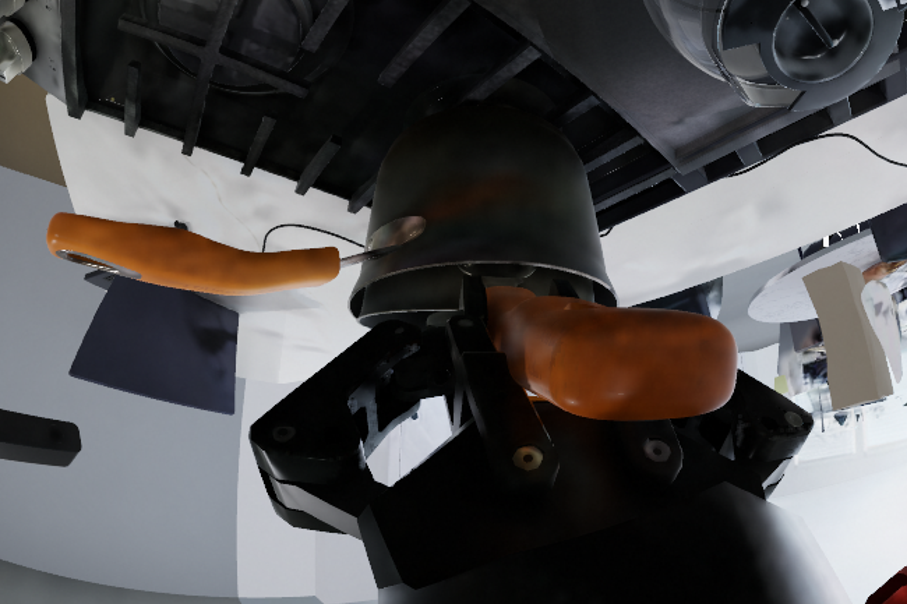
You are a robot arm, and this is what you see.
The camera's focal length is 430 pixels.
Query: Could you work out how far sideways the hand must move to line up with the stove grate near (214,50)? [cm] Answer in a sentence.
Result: Compared with the fingertips, the stove grate near (214,50) sits off to the side by 18 cm to the left.
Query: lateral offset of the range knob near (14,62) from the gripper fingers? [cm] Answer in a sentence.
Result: The sideways correction needed to align the end effector with the range knob near (14,62) is 38 cm to the left.
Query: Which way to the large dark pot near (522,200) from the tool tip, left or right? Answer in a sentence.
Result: With respect to the fingers, the large dark pot near (522,200) is located on the right.
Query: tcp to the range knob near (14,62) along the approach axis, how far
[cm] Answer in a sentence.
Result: The range knob near (14,62) lies ahead of the gripper tips, along the gripper axis, by 9 cm.
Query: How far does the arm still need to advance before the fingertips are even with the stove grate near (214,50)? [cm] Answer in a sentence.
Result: The along-axis distance from the fingertips to the stove grate near (214,50) works out to 11 cm.
